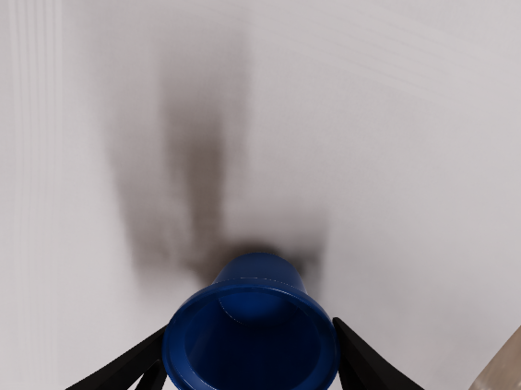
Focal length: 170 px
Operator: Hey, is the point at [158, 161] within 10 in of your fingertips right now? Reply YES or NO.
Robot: YES.
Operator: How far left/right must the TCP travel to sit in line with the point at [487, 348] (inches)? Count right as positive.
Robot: 7.2
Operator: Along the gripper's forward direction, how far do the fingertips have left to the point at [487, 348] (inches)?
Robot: 1.4
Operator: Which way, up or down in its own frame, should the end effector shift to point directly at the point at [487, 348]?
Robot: down
